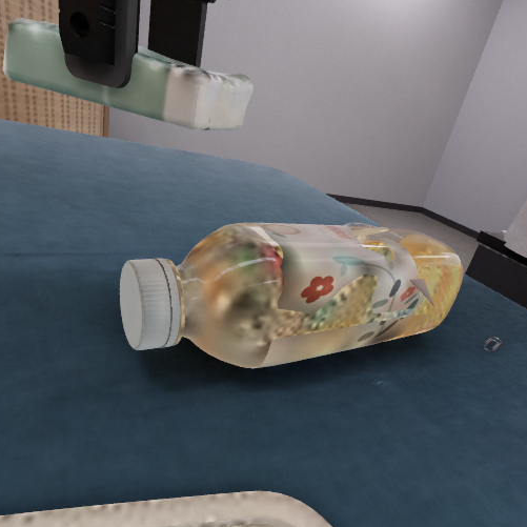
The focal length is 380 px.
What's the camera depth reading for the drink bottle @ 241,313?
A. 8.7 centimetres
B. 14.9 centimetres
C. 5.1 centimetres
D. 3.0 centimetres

B

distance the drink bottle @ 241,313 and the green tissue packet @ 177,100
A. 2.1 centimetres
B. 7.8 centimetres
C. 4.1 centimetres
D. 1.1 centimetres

B

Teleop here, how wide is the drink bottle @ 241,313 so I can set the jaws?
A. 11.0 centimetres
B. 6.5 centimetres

B

